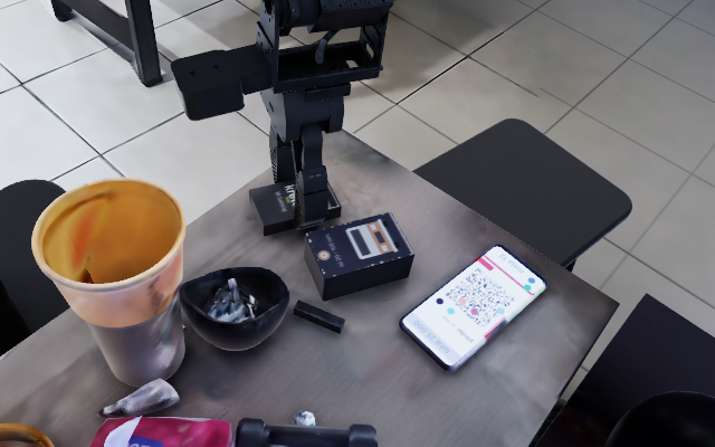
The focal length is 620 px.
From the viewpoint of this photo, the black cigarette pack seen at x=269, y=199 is 66 cm away.
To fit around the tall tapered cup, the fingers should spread 9 cm.
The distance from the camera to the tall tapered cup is 48 cm.
